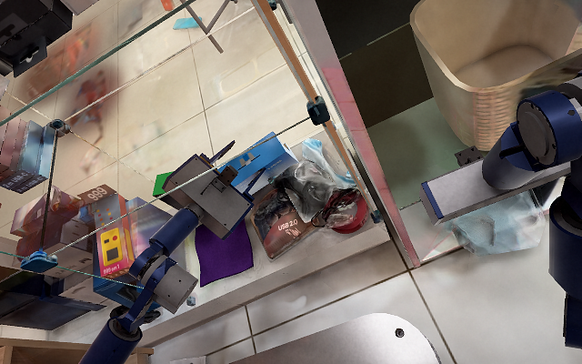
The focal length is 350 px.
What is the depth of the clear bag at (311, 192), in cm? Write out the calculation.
Physical size ≈ 13.1 cm
Opposite edges: (289, 167), (324, 206)
Size in the image = √((324 - 289)² + (206 - 167)²) = 52 px
Depth = focal length · physical size / size in the image = 350 · 13.1 / 52 = 88.2 cm
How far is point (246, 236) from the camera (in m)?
0.903
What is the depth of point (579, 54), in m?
0.404
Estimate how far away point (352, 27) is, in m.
0.729
